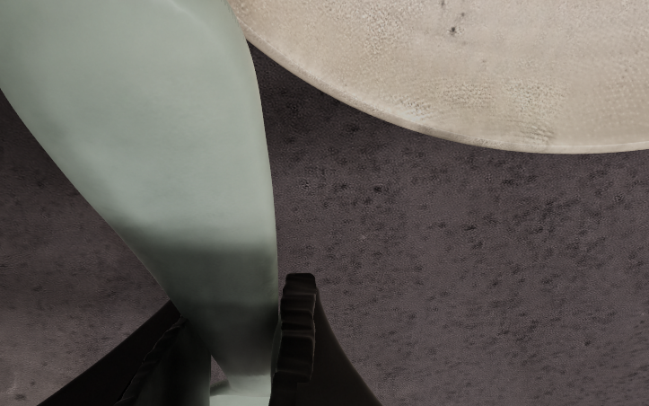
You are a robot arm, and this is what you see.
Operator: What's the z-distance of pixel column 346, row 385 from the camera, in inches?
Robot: 2.9 inches
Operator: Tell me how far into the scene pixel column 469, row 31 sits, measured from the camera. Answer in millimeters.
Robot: 140 millimeters
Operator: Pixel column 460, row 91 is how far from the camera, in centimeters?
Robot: 14.0 centimeters
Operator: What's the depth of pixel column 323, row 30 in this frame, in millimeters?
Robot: 129 millimeters
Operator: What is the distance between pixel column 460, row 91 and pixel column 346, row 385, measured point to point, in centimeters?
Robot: 8.7 centimeters
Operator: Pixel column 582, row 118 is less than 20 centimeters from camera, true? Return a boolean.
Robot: true
